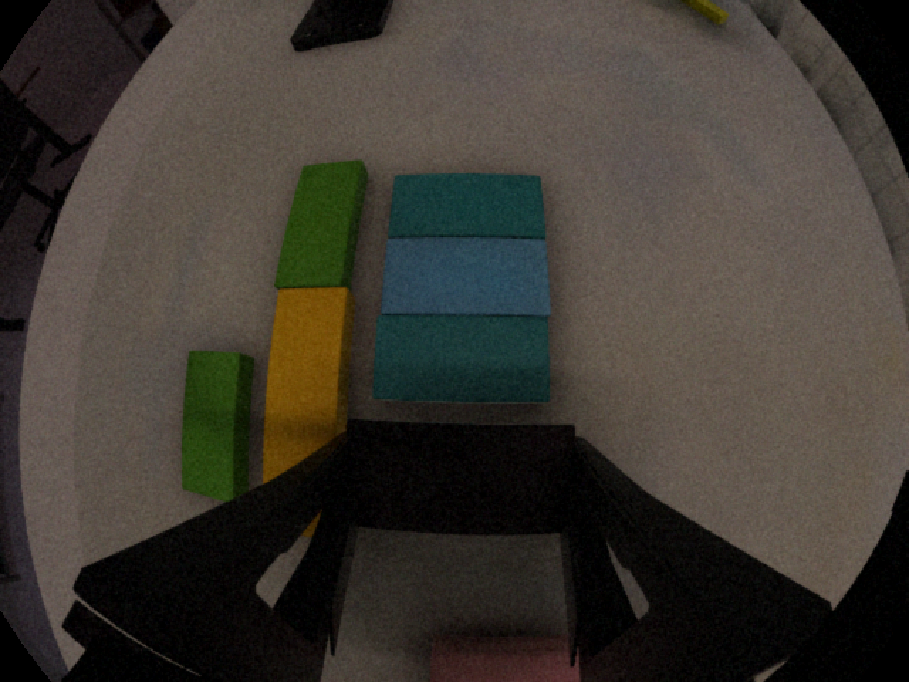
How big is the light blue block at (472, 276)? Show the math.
Real span ≈ 6.2 cm
Opposite edges: (383, 275), (547, 278)
Apparent span = √((547 − 383)² + (278 − 275)²) = 164 px
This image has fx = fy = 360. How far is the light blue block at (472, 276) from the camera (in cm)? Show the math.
Depth = focal length × real span / apparent span = 360 × 6.2 / 164 = 13.6 cm
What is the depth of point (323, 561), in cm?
7.7
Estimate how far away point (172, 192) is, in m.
0.168
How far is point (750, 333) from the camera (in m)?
0.136
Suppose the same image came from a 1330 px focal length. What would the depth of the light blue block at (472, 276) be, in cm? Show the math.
Depth = focal length × real span / apparent span = 1330 × 6.2 / 164 = 50.3 cm
